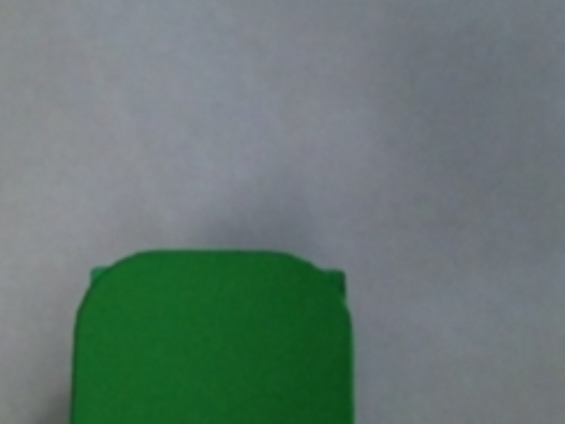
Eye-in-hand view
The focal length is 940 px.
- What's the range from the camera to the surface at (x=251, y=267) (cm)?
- 9.3cm
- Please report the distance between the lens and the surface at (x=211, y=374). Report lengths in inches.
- 3.6in
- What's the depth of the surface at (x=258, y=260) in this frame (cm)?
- 9.4cm
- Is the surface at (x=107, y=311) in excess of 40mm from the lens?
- yep
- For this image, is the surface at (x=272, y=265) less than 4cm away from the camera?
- nope
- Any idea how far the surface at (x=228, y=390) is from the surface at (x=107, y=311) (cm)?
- 1.4cm
